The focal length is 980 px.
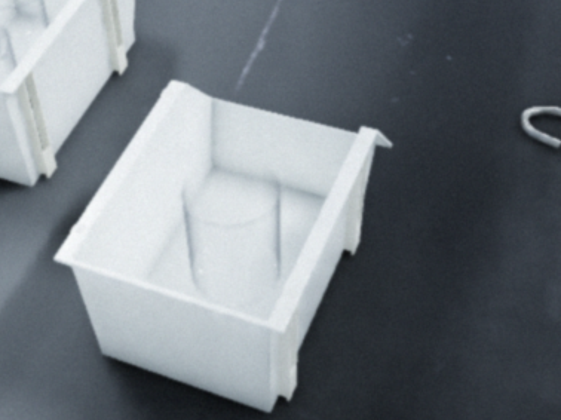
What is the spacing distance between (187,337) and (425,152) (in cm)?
28.9

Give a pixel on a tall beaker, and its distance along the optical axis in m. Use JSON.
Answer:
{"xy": [238, 211], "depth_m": 0.718}

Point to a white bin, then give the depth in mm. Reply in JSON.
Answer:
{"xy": [129, 223], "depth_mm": 666}

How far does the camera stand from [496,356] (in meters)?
0.679

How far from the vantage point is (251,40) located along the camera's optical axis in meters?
0.902

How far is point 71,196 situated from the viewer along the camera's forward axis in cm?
77.9

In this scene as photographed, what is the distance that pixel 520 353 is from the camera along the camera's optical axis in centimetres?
68.1

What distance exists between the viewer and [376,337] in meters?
0.690

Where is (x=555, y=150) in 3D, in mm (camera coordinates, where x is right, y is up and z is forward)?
(215, 46, 806)

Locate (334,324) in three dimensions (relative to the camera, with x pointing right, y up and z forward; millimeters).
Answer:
(38, -81, 697)

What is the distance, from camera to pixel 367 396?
0.658 m

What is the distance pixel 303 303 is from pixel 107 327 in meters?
0.131

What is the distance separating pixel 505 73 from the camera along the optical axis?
86.7 centimetres

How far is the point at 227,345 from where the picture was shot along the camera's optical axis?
59.9cm
